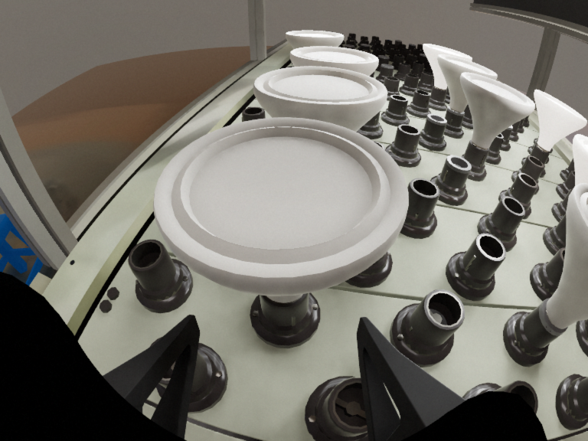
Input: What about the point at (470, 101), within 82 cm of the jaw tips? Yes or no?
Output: Yes.
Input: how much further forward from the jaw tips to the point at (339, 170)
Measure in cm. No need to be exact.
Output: 5 cm more.
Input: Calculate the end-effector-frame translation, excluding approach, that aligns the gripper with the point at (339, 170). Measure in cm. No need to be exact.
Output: I'd say 3 cm right and 6 cm up.
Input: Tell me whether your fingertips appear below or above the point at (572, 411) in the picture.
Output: The fingertips appear above the point at (572, 411) in the picture.
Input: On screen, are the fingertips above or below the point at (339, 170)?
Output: The fingertips appear below the point at (339, 170) in the image.
